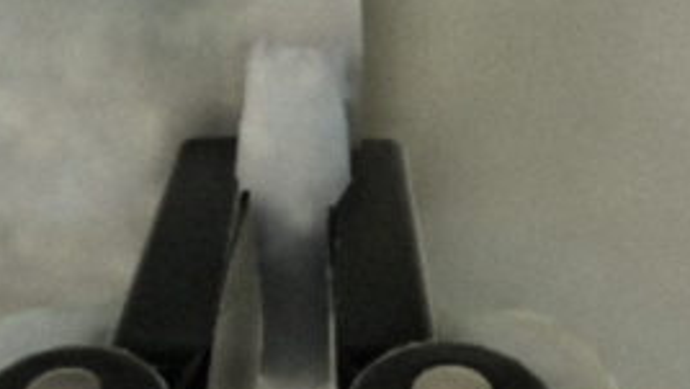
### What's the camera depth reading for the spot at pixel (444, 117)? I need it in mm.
Roughly 116 mm

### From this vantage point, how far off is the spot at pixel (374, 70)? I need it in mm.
Roughly 114 mm

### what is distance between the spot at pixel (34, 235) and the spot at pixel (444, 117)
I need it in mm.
Roughly 44 mm

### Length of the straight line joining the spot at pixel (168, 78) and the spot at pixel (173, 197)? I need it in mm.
Roughly 14 mm

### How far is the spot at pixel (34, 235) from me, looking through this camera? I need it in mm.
Roughly 110 mm

